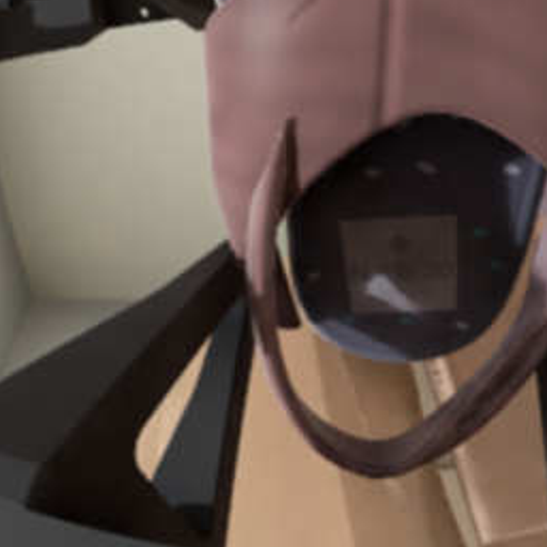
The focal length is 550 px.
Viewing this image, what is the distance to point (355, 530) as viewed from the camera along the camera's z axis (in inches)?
9.36

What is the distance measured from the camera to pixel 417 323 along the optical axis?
12.7cm

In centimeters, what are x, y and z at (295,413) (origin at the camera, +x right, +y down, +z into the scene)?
(0.3, 2.4, 9.4)

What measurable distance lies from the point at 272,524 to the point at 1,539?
24.0cm

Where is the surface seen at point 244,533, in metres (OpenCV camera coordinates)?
(-0.021, 0.135, 0.269)

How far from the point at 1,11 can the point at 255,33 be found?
15.8 cm

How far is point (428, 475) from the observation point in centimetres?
24.9

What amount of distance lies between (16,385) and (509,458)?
9.80 inches

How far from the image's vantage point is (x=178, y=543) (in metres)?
0.081

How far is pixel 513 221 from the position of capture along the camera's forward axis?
0.104 meters

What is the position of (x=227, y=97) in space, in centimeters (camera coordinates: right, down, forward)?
(-0.8, -2.6, 8.1)

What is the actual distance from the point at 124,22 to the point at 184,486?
17.6cm

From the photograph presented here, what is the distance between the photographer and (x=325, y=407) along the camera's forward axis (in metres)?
0.286

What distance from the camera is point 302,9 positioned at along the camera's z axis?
0.227ft

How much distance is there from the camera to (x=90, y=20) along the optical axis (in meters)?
0.180

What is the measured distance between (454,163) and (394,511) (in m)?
0.191

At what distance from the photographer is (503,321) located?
318mm
